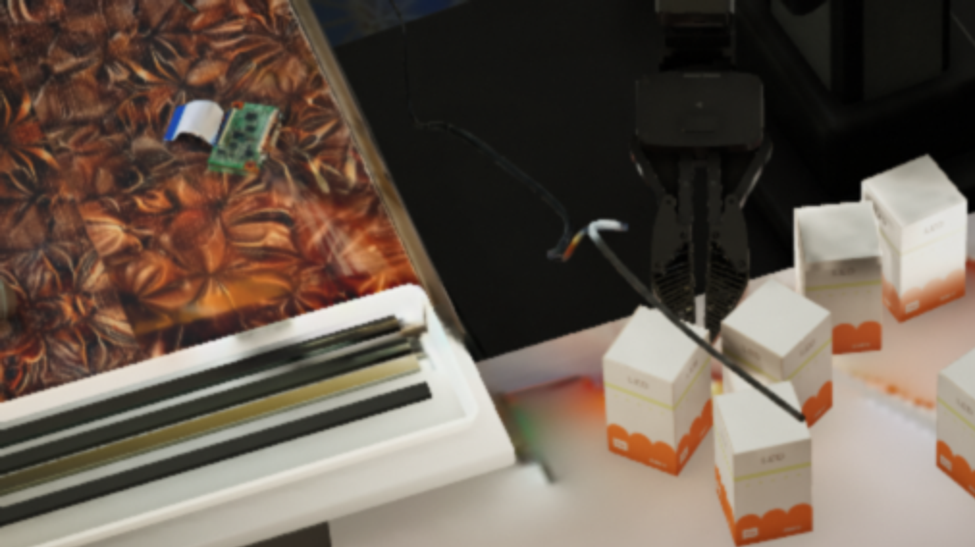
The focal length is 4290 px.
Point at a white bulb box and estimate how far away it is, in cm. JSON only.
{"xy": [856, 307], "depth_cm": 269.8}
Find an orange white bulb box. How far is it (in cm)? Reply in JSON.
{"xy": [923, 228], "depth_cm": 269.1}
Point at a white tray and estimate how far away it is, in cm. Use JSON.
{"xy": [182, 490], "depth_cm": 261.8}
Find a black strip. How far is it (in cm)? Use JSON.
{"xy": [392, 353], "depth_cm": 267.9}
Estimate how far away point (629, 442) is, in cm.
266.5
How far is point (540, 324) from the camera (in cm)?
334.1
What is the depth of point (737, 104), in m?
2.687
